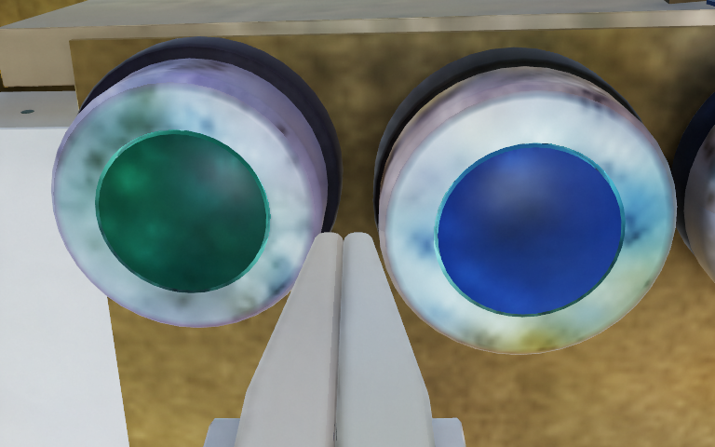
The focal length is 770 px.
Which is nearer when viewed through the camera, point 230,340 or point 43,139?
point 230,340

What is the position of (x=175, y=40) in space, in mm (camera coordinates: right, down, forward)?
(-47, -47, 197)

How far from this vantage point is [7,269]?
0.357m

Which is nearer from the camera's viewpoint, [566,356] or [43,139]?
[566,356]

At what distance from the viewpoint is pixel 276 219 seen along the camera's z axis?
18.4 centimetres

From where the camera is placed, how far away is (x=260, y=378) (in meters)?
0.095

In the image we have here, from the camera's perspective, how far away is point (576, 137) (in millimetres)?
170

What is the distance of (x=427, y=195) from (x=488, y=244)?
0.018 meters

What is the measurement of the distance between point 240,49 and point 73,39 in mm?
49

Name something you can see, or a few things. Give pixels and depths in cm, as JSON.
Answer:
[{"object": "green button", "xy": [191, 209], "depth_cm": 18.1}, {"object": "blue button", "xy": [561, 217], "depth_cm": 17.4}]

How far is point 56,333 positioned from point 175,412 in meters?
0.148

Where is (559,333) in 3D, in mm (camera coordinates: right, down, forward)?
(49, 27, 189)

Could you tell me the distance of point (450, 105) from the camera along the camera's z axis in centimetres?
17.3

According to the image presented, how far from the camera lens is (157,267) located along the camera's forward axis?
188mm

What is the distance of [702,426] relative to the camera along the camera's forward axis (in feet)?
0.799

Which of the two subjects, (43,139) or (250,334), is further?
(43,139)

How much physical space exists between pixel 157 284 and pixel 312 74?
0.224 ft

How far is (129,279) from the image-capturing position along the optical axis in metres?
0.191
